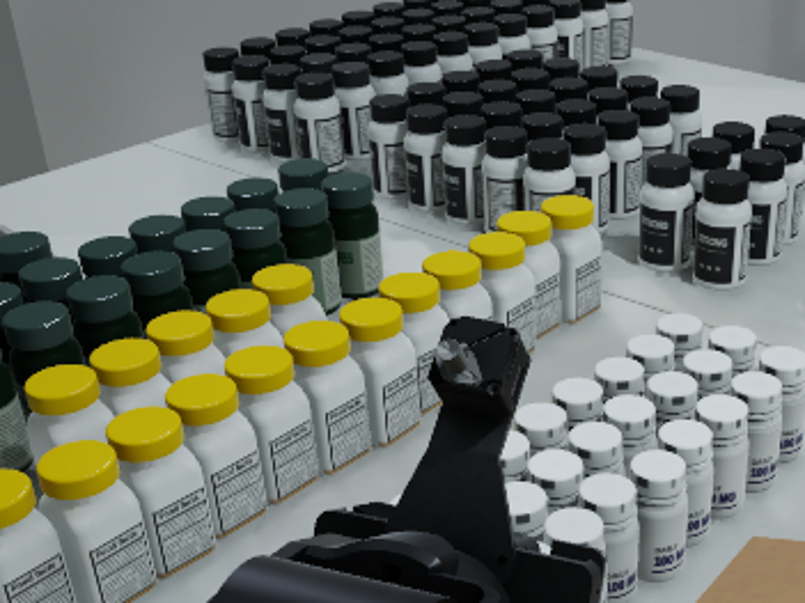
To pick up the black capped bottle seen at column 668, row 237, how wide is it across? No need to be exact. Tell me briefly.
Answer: 0.05m, roughly.
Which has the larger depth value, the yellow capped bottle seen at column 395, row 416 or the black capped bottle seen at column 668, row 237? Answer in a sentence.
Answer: The black capped bottle is further away.
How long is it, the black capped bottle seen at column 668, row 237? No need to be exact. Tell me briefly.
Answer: About 0.11m.
